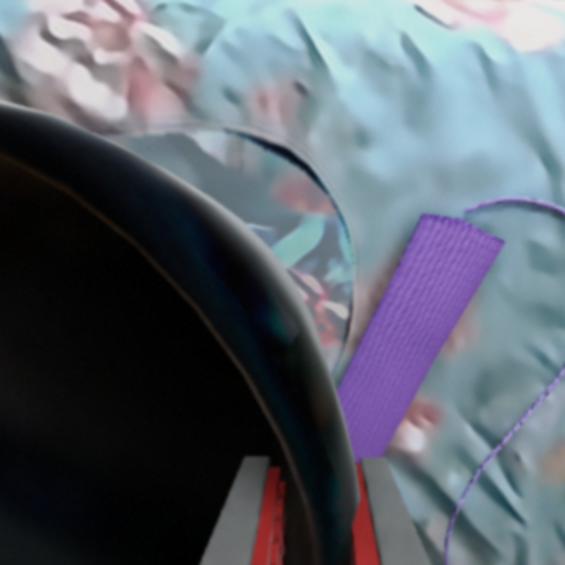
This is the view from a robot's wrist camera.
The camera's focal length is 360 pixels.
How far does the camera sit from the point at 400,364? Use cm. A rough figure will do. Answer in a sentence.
The camera sees the point at 400,364 at a depth of 24 cm.
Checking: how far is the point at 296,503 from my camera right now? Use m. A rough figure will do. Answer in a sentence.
From where the picture was taken, the point at 296,503 is about 0.10 m away.
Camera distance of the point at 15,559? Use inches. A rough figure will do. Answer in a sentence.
From where the picture was taken, the point at 15,559 is about 7 in away.
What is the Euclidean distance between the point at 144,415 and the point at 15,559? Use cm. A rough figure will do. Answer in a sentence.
The segment joining the point at 144,415 and the point at 15,559 has a length of 9 cm.
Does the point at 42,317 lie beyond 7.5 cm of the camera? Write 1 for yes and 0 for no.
1
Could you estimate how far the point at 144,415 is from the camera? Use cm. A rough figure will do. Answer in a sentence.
The point at 144,415 has a depth from the camera of 14 cm.
